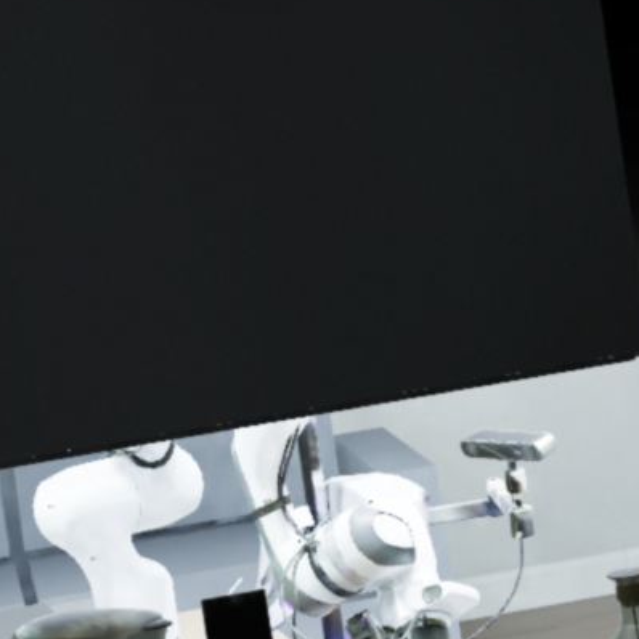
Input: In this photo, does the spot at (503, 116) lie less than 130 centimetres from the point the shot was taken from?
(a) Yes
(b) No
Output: b
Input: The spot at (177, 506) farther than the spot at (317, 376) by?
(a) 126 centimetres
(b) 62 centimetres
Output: a
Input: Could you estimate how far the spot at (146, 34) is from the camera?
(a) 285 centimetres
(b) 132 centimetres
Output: a
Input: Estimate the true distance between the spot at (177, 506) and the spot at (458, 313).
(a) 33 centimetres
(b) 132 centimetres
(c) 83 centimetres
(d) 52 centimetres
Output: b
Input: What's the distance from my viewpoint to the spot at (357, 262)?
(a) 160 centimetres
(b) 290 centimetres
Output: b
